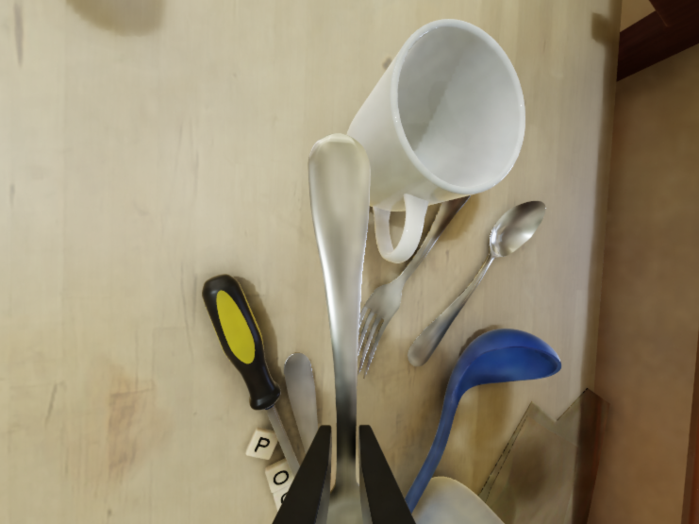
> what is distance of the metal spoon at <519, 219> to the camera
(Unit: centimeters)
It's 27.0 cm away.
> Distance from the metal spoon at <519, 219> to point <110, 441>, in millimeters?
approx 372 mm
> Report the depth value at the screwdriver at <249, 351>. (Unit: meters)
Approximately 0.176 m.
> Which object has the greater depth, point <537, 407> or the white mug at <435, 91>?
It's point <537, 407>.
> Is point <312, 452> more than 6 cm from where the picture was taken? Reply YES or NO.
YES.
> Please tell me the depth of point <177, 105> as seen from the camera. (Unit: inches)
Close to 7.1 in.
